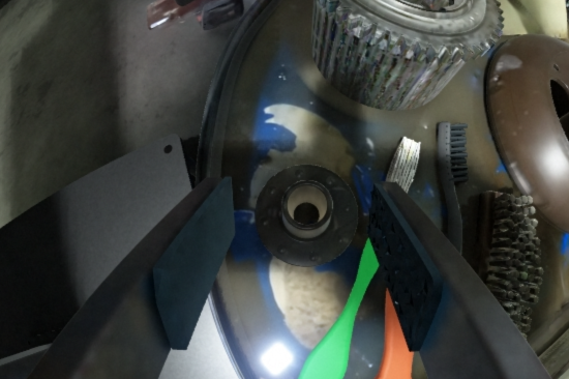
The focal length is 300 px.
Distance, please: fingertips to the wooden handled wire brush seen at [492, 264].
4.6 in, roughly.

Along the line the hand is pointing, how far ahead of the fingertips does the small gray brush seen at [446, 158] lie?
2.8 in in the pointing direction.

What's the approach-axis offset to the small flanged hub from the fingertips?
Around 1.2 in to go.

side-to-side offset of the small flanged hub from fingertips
It comes to 0.3 in to the right.

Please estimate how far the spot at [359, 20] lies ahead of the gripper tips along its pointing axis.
About 1.6 in.

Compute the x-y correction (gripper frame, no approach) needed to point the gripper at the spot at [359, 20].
The gripper should go 0.9 in to the right and 2.7 in up.

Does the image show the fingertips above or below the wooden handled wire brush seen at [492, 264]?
In the image, the fingertips are above the wooden handled wire brush seen at [492, 264].

